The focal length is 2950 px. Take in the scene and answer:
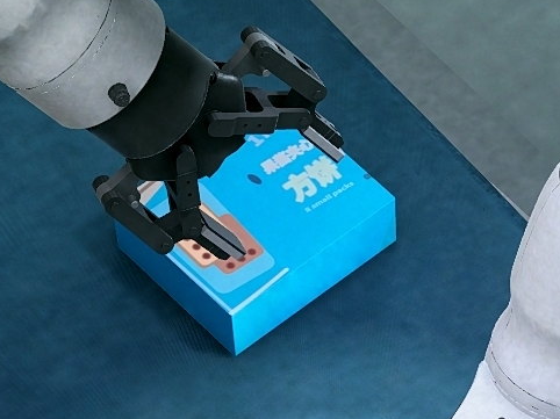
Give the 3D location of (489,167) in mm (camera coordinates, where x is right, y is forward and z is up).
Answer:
(232, 3259, 46)

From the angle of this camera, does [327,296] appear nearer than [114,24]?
No

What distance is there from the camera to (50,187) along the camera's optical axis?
7.482ft

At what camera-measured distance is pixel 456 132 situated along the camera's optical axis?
10.799 ft

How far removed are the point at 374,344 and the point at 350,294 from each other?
0.050m

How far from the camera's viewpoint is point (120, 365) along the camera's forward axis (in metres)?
2.173

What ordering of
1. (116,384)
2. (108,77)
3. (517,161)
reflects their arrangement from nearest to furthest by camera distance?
(108,77)
(116,384)
(517,161)

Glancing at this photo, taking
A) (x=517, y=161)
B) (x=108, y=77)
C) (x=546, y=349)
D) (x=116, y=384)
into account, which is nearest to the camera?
(x=546, y=349)

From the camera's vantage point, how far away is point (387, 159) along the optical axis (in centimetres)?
228.3

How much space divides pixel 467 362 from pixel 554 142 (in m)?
1.144

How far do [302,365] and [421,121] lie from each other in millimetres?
248

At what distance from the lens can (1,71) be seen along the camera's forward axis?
5.337 feet

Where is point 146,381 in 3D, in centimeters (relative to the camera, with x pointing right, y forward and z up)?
(-9.7, 216.3, -12.6)

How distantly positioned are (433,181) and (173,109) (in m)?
0.631

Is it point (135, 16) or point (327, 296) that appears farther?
point (327, 296)

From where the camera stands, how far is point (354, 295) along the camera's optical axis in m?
2.203

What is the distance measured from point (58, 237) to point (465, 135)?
1.110 meters

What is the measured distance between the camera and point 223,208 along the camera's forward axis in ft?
7.196

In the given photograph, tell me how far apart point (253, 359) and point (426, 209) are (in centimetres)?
18.9

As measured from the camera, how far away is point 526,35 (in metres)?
3.377

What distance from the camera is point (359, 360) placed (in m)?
2.166

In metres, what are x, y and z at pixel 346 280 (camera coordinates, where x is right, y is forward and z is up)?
(0.050, 2.212, -0.053)

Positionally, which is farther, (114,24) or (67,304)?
(67,304)
